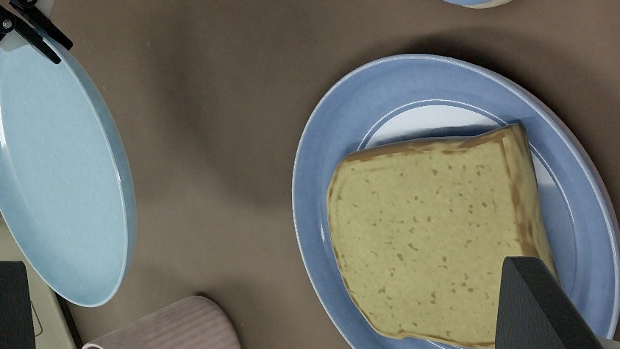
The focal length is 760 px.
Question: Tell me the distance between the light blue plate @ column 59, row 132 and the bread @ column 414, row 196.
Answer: About 0.230 metres, straight-line.

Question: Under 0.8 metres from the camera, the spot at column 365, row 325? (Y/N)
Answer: Y

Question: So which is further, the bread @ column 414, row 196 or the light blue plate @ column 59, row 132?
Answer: I think the light blue plate.

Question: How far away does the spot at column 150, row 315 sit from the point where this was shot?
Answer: About 0.579 metres.

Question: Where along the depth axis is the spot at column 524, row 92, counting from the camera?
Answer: Its depth is about 0.342 metres.

